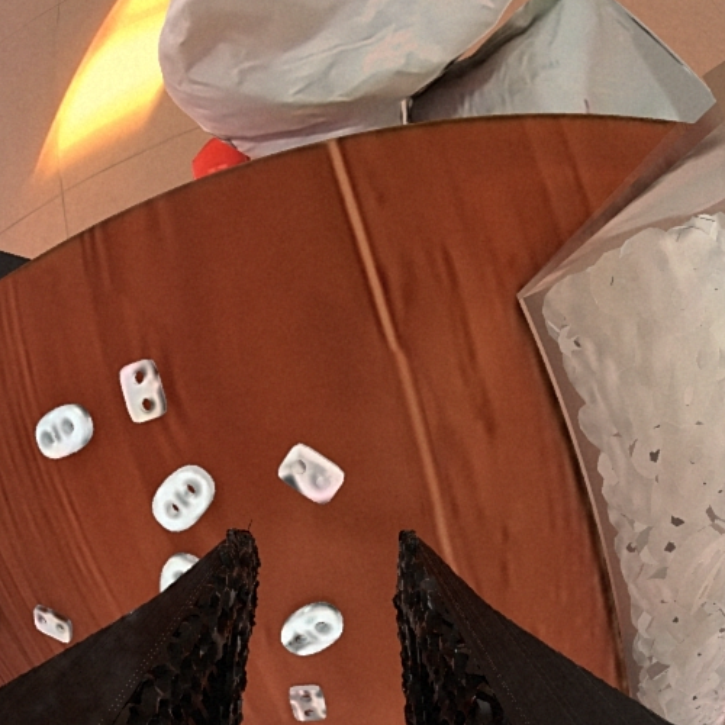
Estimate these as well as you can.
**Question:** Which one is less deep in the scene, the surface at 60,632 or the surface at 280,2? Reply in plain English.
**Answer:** the surface at 60,632

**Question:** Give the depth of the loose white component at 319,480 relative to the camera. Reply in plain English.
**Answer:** That's 12.2 cm.

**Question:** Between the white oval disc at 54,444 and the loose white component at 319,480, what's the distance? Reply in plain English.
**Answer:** My estimate is 8.9 cm.

